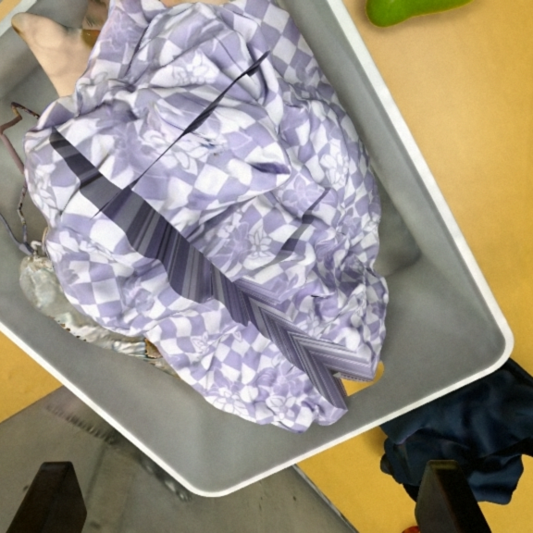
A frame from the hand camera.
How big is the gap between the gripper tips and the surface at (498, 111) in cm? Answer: 39.6
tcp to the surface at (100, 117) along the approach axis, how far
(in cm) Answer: 17.3
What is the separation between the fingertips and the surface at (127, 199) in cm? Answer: 21.1
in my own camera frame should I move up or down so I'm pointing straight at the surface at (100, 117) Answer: up
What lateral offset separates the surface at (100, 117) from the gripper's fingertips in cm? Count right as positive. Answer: -8.7
